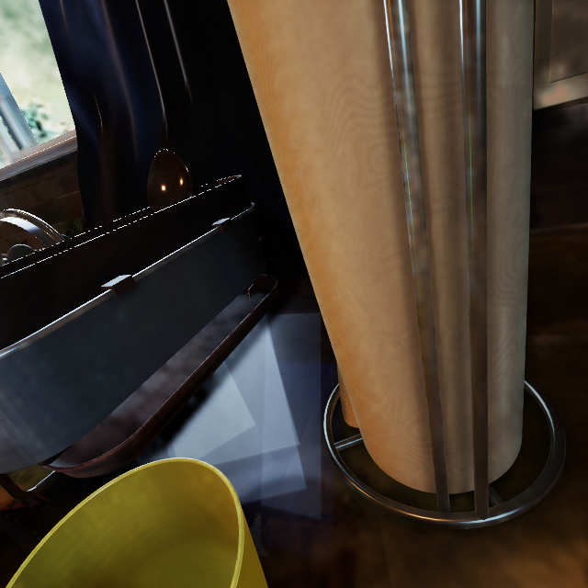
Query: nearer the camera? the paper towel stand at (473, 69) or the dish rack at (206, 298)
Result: The paper towel stand
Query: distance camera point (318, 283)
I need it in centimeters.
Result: 14.1 cm
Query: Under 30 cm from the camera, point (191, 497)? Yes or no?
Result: Yes
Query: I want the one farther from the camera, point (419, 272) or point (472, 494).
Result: Point (472, 494)
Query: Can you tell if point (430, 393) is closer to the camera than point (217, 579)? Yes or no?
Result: Yes
